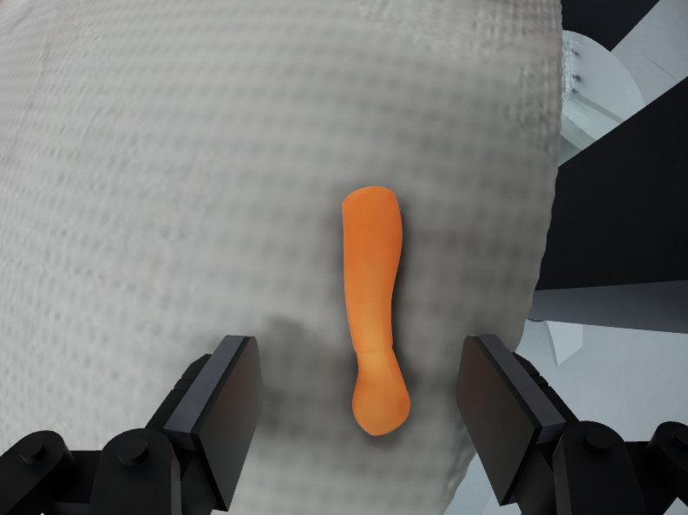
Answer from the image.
> Along the viewing direction, how far away is the point at (274, 246)?
The depth is 10.6 cm.
> Depth estimate for the point at (437, 215), please.
That's 10.5 cm.
> Give me the direct distance from the point at (56, 326) to the point at (651, 298).
Around 33.7 cm.
> Does the point at (432, 450) fall at a range of less than 20 cm from the camera? Return a boolean.
true
> Is the point at (651, 298) nearer to the camera than the point at (56, 326), or the other way round?
the point at (56, 326)
> Less than 20 cm between the lens and the point at (173, 325)? Return a boolean.
true
> Could you estimate how far the point at (282, 128) is from the camera?
It's roughly 11.1 cm from the lens.
